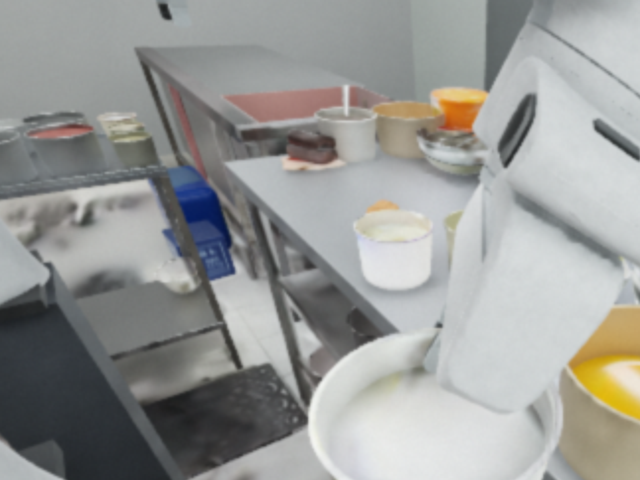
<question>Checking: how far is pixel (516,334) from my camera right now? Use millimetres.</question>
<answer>148 mm.</answer>
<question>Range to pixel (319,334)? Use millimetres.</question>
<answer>1237 mm.</answer>
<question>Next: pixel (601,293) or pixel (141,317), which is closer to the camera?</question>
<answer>Pixel (601,293).</answer>
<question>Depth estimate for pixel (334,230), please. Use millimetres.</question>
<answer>1022 mm.</answer>
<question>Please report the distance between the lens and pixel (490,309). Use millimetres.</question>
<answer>149 mm.</answer>
